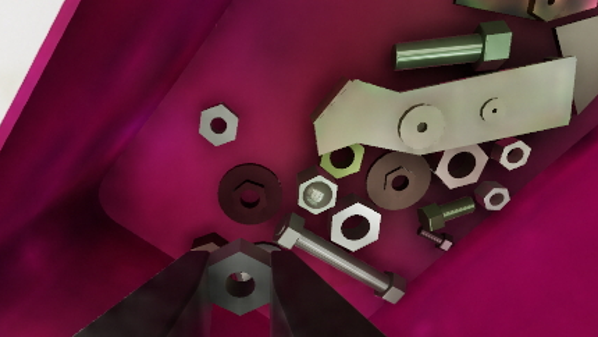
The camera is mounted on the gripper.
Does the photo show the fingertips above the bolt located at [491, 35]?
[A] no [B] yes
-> A
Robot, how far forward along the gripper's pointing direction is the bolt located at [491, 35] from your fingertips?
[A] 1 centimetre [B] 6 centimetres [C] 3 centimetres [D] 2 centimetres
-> B
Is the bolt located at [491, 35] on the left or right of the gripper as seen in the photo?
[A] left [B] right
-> B
